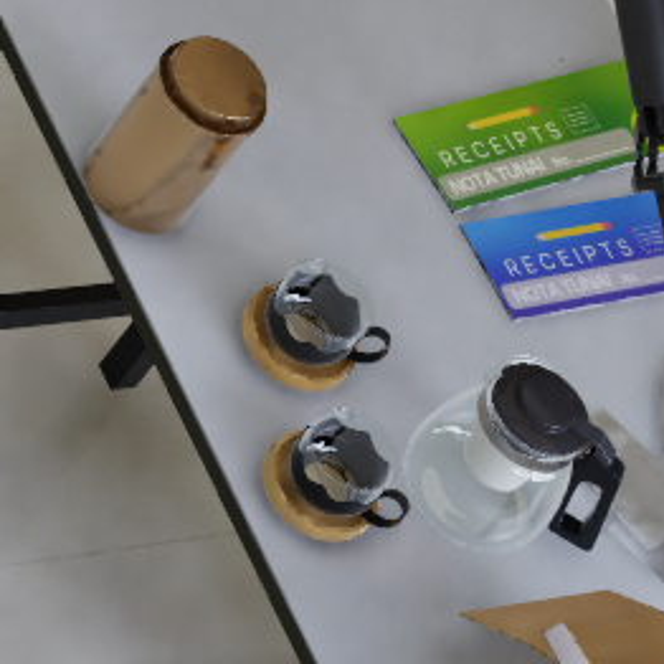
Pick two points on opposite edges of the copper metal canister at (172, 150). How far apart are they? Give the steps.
True size ≈ 8.6 cm
Endpoints: (121, 110), (212, 182)
Apparent size = sqrt((212 - 121)^2 + (182 - 110)^2) = 116 px
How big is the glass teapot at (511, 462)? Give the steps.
True size ≈ 16.1 cm
Endpoints: (456, 396), (587, 552)
Apparent size = sqrt((587 - 456)^2 + (552 - 396)^2) = 204 px
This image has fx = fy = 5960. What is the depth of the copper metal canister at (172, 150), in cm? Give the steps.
Depth = focal length * true size / apparent size = 5960 * 8.6 / 116 = 441.9 cm
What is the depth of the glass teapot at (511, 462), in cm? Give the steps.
Depth = focal length * true size / apparent size = 5960 * 16.1 / 204 = 470.4 cm
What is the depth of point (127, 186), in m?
4.46
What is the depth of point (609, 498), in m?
4.46
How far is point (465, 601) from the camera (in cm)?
444.0
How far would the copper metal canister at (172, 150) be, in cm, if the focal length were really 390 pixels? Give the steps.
Depth = focal length * true size / apparent size = 390 * 8.6 / 116 = 28.9 cm
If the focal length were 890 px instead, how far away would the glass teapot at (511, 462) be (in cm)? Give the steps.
Depth = focal length * true size / apparent size = 890 * 16.1 / 204 = 70.2 cm
